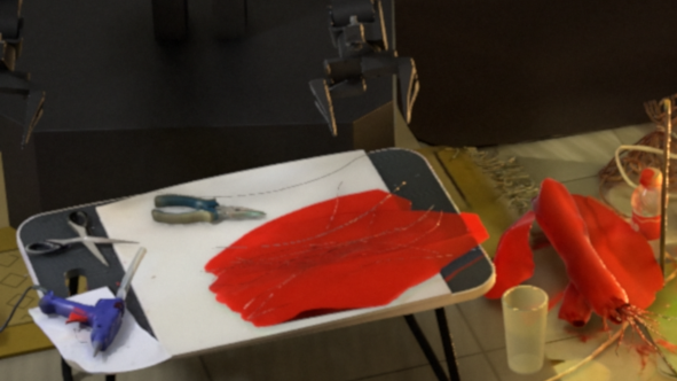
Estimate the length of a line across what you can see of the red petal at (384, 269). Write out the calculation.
Physical span ~ 37.1 cm
Edges: (238, 313), (483, 241)
Span in the image = sqrt((483 - 238)**2 + (313 - 241)**2) = 255 px
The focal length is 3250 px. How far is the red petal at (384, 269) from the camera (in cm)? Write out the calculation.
Depth = focal length * physical span / span in the image = 3250 * 37.1 / 255 = 472.8 cm
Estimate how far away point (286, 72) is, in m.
5.024
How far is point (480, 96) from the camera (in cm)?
540.3
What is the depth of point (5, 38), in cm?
458.7
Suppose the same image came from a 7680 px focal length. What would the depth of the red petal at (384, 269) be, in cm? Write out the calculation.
Depth = focal length * physical span / span in the image = 7680 * 37.1 / 255 = 1117.4 cm
